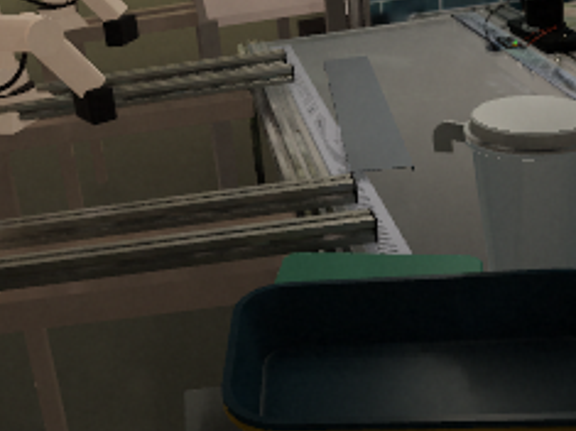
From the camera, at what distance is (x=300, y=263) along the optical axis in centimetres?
97.9

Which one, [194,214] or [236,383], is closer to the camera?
[236,383]

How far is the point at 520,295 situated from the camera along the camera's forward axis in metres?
0.82

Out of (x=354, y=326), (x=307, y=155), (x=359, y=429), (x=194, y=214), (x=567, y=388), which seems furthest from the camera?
(x=307, y=155)

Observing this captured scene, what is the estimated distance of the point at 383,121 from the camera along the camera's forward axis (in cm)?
138.3

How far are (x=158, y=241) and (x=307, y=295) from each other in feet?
0.84

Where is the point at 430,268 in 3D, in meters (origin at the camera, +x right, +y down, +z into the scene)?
(0.138, 0.051, 0.951)

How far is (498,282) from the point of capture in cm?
82.1

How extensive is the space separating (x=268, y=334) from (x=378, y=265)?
0.585 feet

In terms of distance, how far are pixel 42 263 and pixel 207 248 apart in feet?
0.60

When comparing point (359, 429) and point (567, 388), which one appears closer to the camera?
point (359, 429)

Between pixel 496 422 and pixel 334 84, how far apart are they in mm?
999

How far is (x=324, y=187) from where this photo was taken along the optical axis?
1124 mm

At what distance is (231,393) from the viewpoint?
27.36 inches

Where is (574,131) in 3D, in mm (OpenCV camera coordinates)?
(229, -70, 787)

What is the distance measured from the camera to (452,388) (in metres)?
0.78

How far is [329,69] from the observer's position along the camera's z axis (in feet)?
5.46
